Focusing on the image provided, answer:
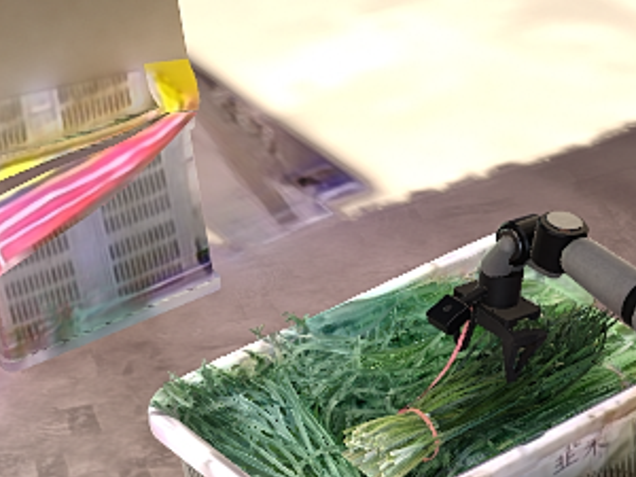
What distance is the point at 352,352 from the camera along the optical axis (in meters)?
3.168

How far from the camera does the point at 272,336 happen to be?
3216 millimetres

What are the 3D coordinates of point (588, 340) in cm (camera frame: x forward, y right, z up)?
(310.1, 36.7, -13.8)

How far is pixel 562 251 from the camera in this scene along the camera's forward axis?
9.176ft

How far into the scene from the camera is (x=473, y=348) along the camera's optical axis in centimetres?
307.8

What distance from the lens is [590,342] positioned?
3099 millimetres

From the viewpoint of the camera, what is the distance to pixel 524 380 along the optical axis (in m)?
2.982

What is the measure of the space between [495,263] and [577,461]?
0.318 metres

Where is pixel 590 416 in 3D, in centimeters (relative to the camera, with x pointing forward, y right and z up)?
(295.9, 35.4, -23.1)

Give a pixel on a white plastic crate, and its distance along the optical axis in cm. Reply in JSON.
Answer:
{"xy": [571, 442], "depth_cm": 294.4}

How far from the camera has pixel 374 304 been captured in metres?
3.287

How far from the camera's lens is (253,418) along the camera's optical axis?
3.092 m

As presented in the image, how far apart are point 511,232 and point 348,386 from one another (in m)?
0.376
